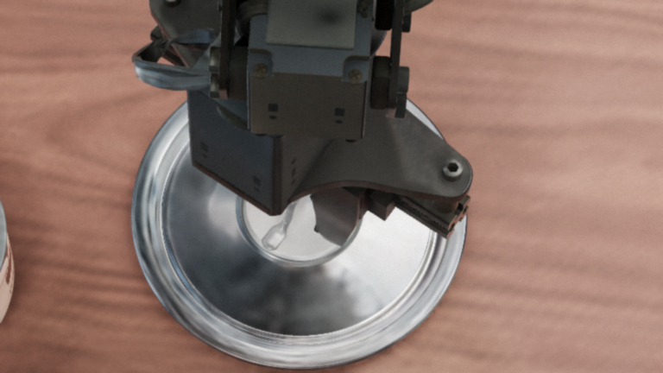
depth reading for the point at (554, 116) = 752 mm
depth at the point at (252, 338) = 720 mm
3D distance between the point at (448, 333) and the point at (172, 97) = 113 mm
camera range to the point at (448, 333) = 723 mm
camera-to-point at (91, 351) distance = 717 mm
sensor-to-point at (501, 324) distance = 724 mm
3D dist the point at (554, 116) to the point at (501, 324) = 70 mm
